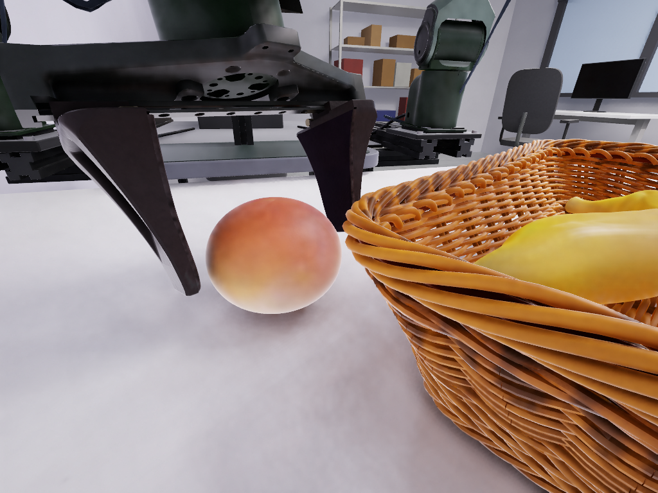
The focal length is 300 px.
The camera depth at the red peach at 266,264 is 5in.
In this photo, of the point at 603,375 and the point at 264,300, the one closer to the camera is the point at 603,375.
The camera depth at the point at 473,56 is 18in.
Comparing the point at 432,411 and the point at 215,324, the more distant object is the point at 215,324.
From the lens, the point at 311,143 is about 7in away.
The z-distance from the camera to the point at 615,293 is 4in.
